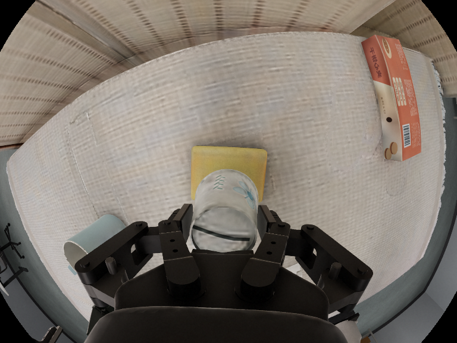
Compute the left/right, up/down and forward/back components of the move to the orange cardboard box at (394, 80), in the hand frame.
[a] left 28.3 cm, up 18.4 cm and forward 6.1 cm
[b] left 28.3 cm, down 18.4 cm and forward 6.1 cm
[c] right 28.3 cm, up 18.4 cm and forward 6.1 cm
[d] right 28.3 cm, down 18.4 cm and forward 6.1 cm

c

